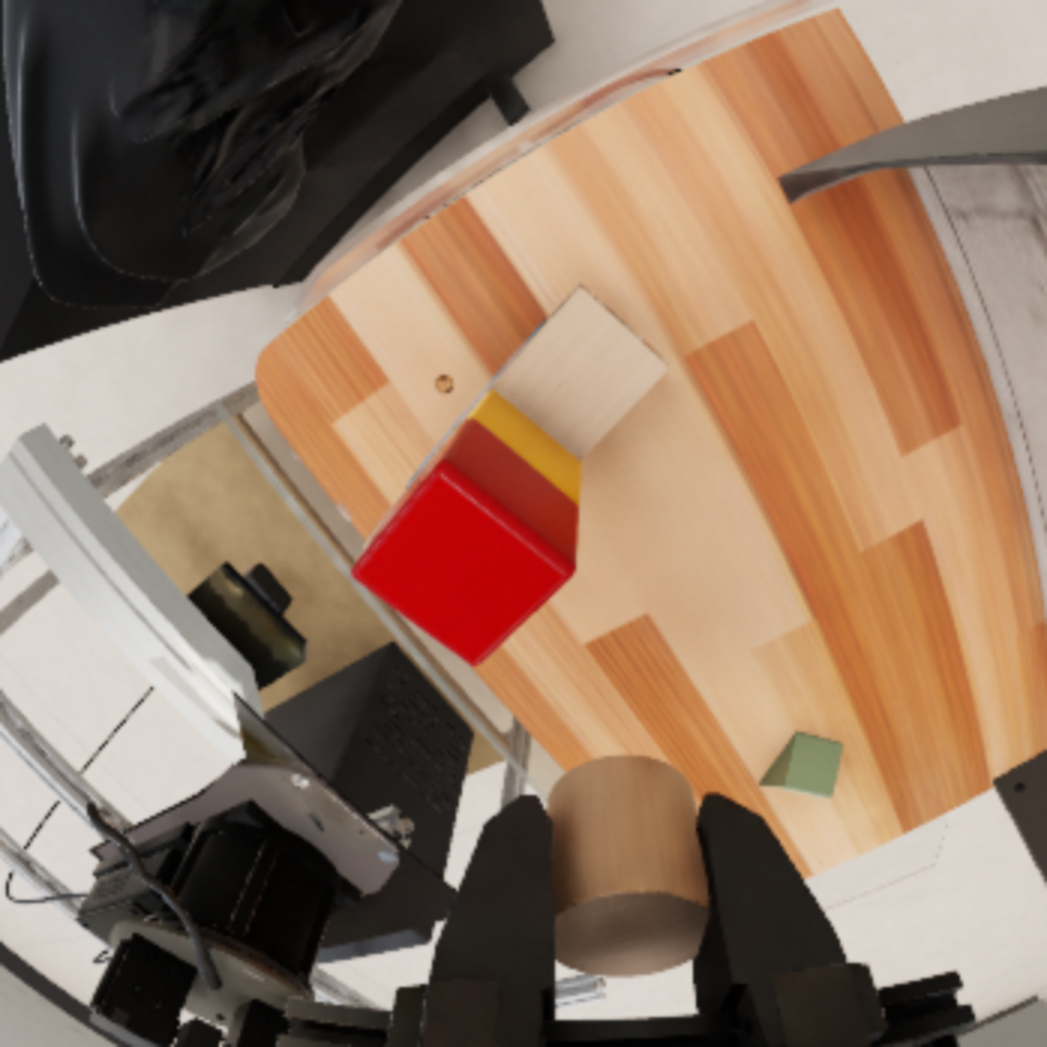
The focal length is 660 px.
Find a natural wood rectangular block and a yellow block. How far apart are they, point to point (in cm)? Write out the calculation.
Natural wood rectangular block: at (604, 376), depth ≈ 15.2 cm
Yellow block: at (526, 439), depth ≈ 14.3 cm
Difference across the image ≈ 2.5 cm
Depth difference = 15.2 − 14.3 = 0.9 cm
Distance = √(difference across the image² + depth difference²) = √(2.5² + 0.9²) = 2.7 cm
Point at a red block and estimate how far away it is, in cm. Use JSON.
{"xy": [466, 574], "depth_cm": 11.1}
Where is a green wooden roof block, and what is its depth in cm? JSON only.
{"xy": [811, 757], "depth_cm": 29.4}
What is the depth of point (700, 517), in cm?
24.7
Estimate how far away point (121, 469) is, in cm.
42.0
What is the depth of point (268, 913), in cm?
26.6
